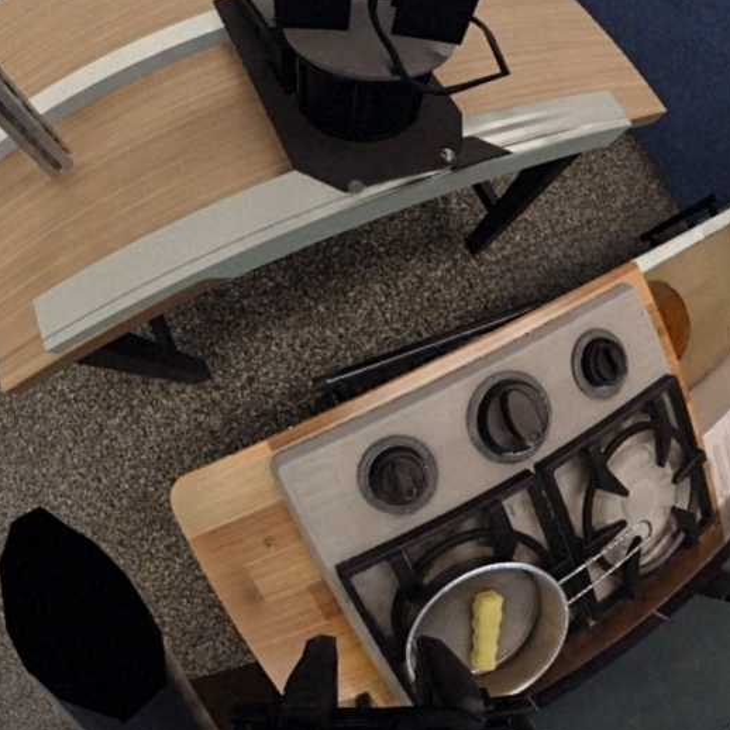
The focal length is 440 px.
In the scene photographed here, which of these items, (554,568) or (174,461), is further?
(174,461)

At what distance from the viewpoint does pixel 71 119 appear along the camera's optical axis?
0.269 m

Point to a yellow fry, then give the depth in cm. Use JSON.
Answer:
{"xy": [489, 625], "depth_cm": 21.5}

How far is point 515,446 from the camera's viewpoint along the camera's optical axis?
24.8 centimetres

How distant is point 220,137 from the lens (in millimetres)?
277

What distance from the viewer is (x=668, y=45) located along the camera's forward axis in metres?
0.632

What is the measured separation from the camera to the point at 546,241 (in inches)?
33.94

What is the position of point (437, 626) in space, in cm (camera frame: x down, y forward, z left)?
(15.6, 22.6, -4.4)

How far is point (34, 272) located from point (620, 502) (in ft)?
1.503

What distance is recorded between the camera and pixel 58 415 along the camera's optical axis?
0.740 metres

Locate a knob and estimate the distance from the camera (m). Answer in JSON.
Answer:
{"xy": [510, 407], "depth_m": 0.240}

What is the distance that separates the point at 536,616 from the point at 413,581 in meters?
0.088

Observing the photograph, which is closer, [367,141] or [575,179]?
[367,141]

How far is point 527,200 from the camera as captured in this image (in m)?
0.594

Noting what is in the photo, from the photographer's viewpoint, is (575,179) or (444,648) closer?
(444,648)

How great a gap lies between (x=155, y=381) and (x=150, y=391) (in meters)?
0.022

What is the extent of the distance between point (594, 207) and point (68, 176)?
1.018 metres

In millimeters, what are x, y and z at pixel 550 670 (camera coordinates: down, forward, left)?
(238, 260, -145)

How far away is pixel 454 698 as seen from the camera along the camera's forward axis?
10.5 cm
